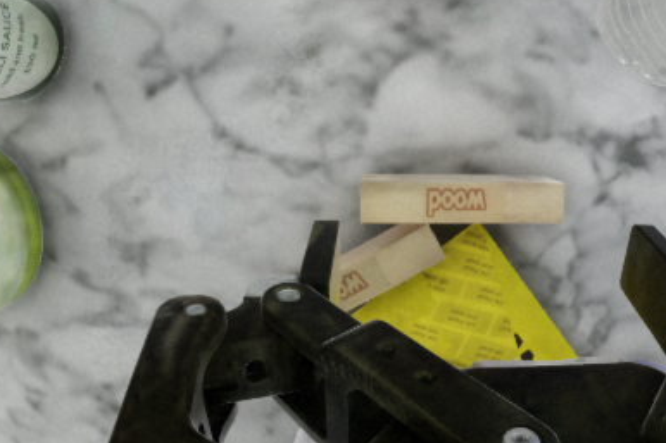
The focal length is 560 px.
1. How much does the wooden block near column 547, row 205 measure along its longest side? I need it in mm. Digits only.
74
